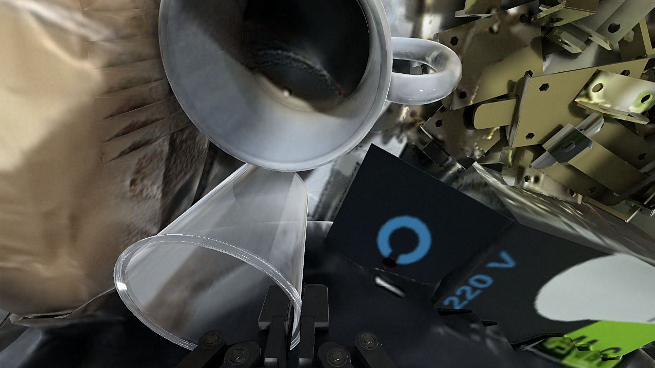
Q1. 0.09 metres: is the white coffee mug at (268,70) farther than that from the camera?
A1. yes

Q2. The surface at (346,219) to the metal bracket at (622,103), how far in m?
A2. roughly 0.152 metres

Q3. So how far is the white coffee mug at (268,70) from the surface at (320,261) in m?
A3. roughly 0.122 metres

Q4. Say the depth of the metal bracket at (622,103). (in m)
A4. roughly 0.143 metres

